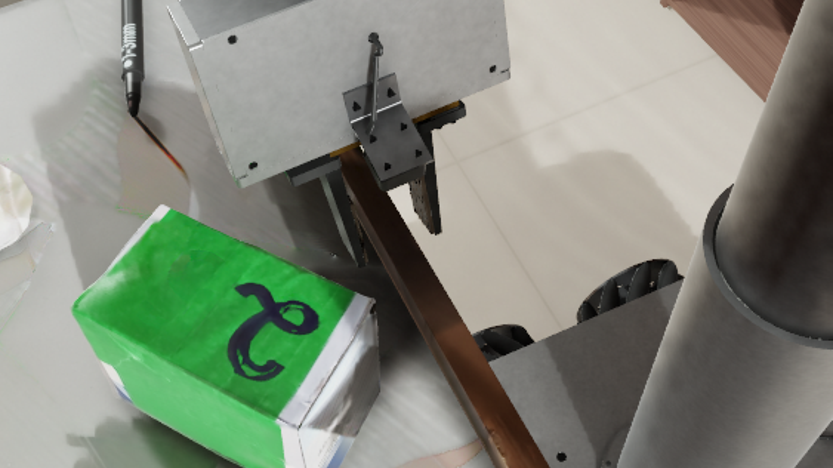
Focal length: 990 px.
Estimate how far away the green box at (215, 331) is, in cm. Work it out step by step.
True size ≈ 15.3 cm
Edges: (105, 271), (367, 416)
Size in the image = √((367 - 105)² + (416 - 271)²) = 299 px
Depth = focal length · true size / size in the image = 990 · 15.3 / 299 = 50.7 cm
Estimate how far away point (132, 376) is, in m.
0.504
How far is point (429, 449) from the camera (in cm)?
52.1
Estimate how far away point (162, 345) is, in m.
0.460
